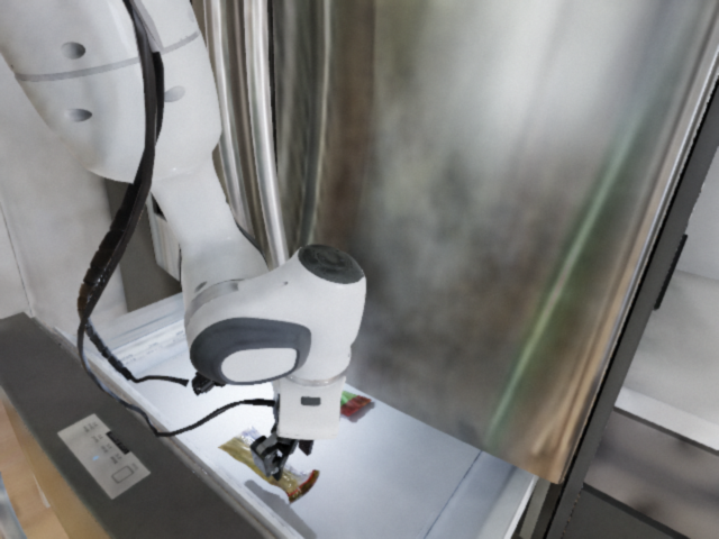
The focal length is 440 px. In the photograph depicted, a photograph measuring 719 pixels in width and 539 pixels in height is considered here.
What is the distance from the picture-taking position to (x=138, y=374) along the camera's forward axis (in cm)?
90.3

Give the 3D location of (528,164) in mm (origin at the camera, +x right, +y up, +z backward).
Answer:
(162, 101, -417)

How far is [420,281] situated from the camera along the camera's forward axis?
20.87 inches

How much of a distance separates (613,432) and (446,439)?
0.881 feet

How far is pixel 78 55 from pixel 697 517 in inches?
35.12

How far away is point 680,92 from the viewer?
1.121 feet

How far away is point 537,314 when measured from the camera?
1.528 feet

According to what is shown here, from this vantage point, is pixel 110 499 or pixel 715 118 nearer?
pixel 715 118

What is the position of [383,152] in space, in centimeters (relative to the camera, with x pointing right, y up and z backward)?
(2.8, 13.4, -49.8)

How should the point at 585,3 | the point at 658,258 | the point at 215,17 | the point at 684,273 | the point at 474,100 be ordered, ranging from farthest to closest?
1. the point at 684,273
2. the point at 215,17
3. the point at 658,258
4. the point at 474,100
5. the point at 585,3

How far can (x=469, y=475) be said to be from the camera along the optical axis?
2.104 ft

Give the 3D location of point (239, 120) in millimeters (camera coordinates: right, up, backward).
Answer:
(-172, 214, -626)

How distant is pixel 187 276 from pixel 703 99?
482 mm

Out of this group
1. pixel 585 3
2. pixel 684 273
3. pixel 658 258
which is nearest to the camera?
pixel 585 3

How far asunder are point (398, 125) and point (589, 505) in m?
0.70

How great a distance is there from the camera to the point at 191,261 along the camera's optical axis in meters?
0.46

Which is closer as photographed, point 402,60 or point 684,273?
point 402,60

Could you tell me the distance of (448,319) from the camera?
52.7 centimetres

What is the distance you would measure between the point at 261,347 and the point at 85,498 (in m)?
0.30

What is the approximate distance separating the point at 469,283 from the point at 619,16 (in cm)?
27.6

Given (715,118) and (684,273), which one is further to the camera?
(684,273)

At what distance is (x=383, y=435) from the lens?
792 millimetres

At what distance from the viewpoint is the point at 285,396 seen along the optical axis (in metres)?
0.46
